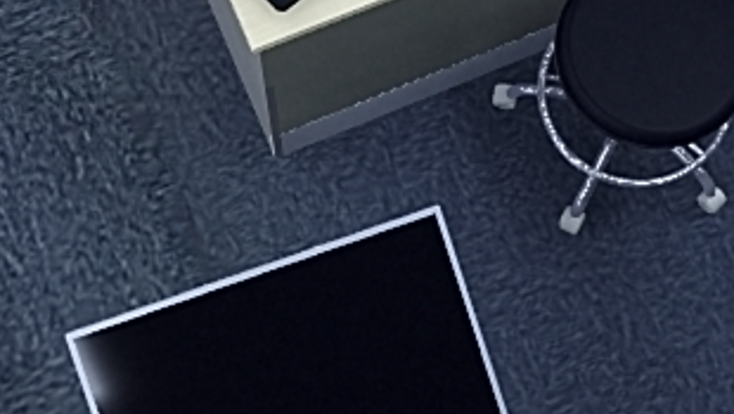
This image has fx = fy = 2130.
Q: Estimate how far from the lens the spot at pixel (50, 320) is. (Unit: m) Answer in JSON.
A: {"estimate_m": 3.87}
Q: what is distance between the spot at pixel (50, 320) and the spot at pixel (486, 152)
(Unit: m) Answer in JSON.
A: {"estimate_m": 0.84}
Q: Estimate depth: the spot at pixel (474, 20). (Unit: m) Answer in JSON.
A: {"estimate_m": 3.60}
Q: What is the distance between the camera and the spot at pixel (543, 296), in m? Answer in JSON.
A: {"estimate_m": 3.88}
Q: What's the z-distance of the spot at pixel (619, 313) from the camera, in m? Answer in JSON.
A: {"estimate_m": 3.88}
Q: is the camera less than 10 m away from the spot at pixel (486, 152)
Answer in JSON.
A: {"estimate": true}
